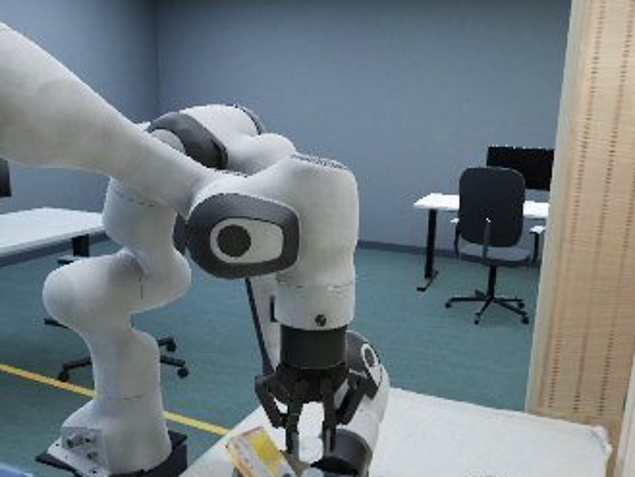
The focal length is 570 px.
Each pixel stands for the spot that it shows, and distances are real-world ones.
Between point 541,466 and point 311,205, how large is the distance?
0.802 m

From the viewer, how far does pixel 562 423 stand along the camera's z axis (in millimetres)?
1202

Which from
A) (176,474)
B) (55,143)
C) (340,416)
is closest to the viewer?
(55,143)

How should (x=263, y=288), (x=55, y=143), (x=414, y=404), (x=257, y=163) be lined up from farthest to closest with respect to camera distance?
(x=414, y=404) → (x=263, y=288) → (x=257, y=163) → (x=55, y=143)

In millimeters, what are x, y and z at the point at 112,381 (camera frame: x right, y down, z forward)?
(-350, 248, 1013)

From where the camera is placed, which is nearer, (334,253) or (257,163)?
(334,253)

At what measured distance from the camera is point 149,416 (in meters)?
1.051

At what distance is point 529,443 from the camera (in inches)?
44.41

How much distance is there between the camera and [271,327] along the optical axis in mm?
890

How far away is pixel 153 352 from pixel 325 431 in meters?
0.486

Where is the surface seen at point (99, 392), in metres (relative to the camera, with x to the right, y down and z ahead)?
(-0.379, 0.273, 1.032)

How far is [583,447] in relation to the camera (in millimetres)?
1113

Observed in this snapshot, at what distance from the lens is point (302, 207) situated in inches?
22.50

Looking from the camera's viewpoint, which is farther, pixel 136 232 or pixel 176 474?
pixel 176 474

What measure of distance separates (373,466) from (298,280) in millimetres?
617

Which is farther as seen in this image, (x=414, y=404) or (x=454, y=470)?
(x=414, y=404)

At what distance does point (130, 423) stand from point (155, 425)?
49mm

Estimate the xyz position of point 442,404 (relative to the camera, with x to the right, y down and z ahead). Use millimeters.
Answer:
(293, 387, 1288)

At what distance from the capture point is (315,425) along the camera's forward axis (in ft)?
3.930

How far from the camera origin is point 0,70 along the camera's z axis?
504mm

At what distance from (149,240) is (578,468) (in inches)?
35.11

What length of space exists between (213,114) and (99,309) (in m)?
0.374

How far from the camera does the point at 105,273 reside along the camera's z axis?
96.1 centimetres
